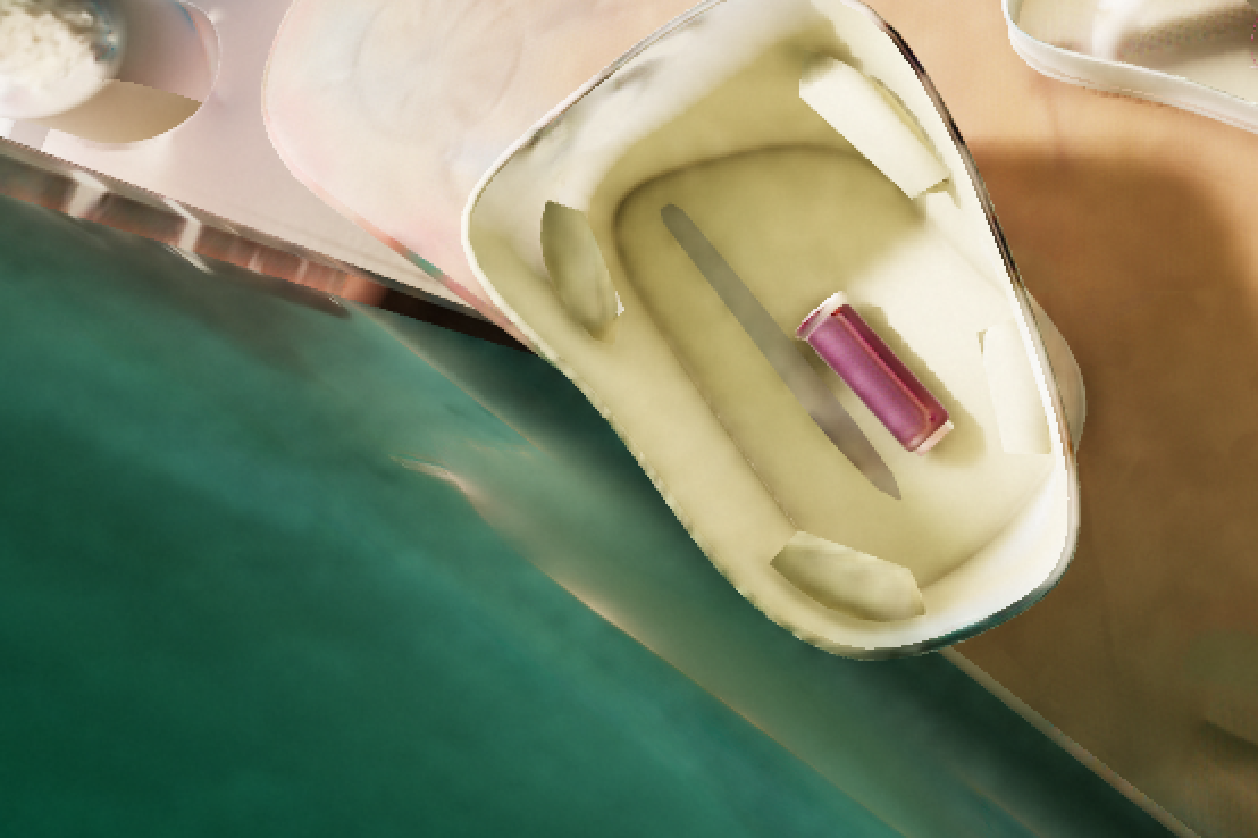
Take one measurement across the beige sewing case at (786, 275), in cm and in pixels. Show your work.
True size ~ 18.9 cm
Endpoints: (610, 63), (1050, 592)
Size in the image = sqrt((1050 - 610)**2 + (592 - 63)**2) = 688 px
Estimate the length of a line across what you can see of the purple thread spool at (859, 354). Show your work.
True size ~ 6.2 cm
Endpoints: (815, 308), (941, 440)
Size in the image = sqrt((941 - 815)**2 + (440 - 308)**2) = 182 px
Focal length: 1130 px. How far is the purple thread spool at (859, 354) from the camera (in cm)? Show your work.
Depth = focal length * true size / size in the image = 1130 * 6.2 / 182 = 38.5 cm
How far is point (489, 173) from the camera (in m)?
0.321
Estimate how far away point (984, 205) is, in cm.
31.2
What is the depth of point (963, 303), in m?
0.408
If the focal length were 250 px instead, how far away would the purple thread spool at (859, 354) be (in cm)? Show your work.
Depth = focal length * true size / size in the image = 250 * 6.2 / 182 = 8.5 cm
